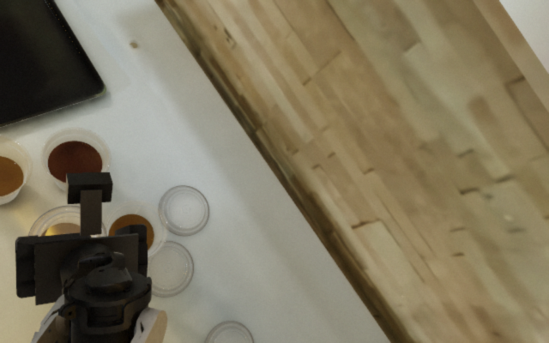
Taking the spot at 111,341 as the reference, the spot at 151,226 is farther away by 0.33 metres.
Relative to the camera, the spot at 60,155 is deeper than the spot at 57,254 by 0.18 metres.
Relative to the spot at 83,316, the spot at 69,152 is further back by 0.30 metres.
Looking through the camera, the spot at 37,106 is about 0.65 metres away.
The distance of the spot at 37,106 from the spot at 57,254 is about 0.35 metres.
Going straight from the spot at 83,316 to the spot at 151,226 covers 0.35 metres.
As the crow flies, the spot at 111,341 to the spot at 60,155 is 0.38 metres.
